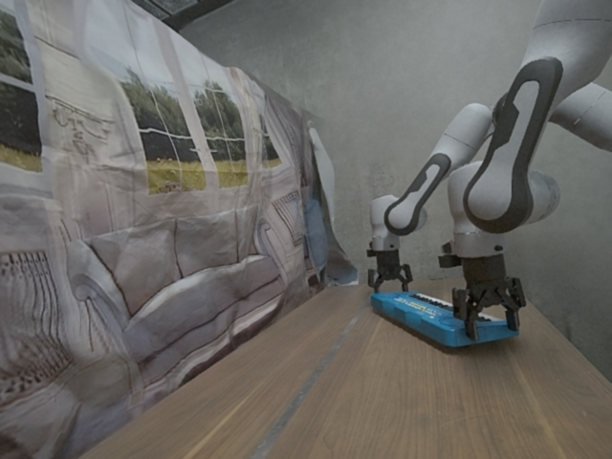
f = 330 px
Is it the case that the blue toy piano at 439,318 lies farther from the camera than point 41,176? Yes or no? yes
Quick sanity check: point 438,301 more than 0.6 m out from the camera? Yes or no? yes
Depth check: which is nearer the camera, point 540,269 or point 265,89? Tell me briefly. point 540,269
